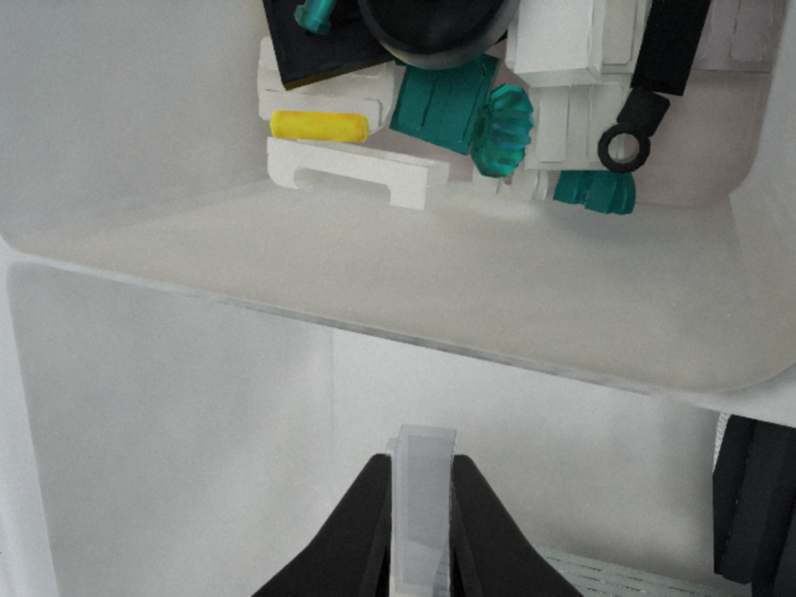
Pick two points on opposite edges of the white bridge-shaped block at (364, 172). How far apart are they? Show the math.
Actual size ≈ 3.4 cm
Edges: (267, 156), (446, 187)
Size in pixels = √((446 − 267)² + (187 − 156)²) = 182 px
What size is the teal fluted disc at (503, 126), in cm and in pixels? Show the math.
Actual size ≈ 1.5 cm
Edges: (491, 177), (514, 86)
Size in pixels = √((514 − 491)² + (177 − 86)²) = 94 px
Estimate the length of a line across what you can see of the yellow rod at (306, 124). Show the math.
Actual size ≈ 1.7 cm
Edges: (270, 123), (369, 128)
Size in pixels = √((369 − 270)² + (128 − 123)²) = 99 px
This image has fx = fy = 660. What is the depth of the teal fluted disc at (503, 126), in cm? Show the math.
Depth = focal length × actual size ÷ size in pixels = 660 × 1.5 ÷ 94 = 10.5 cm
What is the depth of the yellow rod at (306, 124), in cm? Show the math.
Depth = focal length × actual size ÷ size in pixels = 660 × 1.7 ÷ 99 = 11.3 cm
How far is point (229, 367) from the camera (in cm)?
12.6
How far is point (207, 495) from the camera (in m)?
0.128
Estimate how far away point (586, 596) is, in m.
0.126
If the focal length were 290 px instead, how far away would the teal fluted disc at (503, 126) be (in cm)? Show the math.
Depth = focal length × actual size ÷ size in pixels = 290 × 1.5 ÷ 94 = 4.6 cm
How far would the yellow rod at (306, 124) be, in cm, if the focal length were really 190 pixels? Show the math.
Depth = focal length × actual size ÷ size in pixels = 190 × 1.7 ÷ 99 = 3.3 cm
